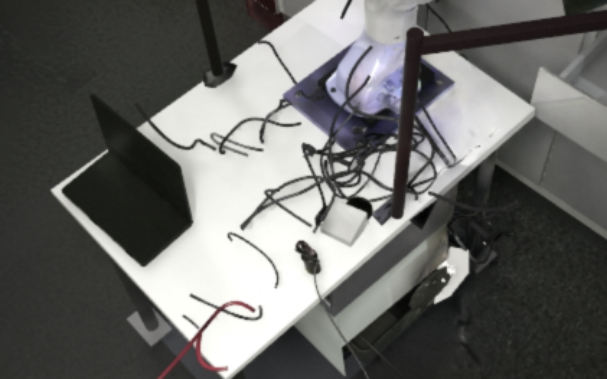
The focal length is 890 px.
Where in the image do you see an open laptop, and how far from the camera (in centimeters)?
[146, 222], 185.2 centimeters

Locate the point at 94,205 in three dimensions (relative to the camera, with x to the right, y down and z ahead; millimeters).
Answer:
(-441, 34, 1885)

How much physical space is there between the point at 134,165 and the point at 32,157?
1.17 metres

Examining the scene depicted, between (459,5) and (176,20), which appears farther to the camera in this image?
(176,20)

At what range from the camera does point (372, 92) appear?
6.319ft

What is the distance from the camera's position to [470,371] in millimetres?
2433

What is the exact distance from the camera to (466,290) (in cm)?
256.3

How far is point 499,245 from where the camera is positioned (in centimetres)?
263.4

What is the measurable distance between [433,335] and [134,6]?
5.377 ft

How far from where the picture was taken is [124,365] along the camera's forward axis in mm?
2510

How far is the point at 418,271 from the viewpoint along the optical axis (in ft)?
7.40

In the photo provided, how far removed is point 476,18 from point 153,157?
3.239ft

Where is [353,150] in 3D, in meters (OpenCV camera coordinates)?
(0.108, -0.083, 1.891)

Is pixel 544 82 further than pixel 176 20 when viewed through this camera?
No

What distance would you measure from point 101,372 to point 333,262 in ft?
3.35

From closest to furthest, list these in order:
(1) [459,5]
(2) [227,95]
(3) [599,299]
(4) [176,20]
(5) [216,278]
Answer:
(5) [216,278] → (2) [227,95] → (1) [459,5] → (3) [599,299] → (4) [176,20]

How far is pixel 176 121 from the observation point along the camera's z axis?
6.618 feet

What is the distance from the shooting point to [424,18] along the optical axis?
96.19 inches
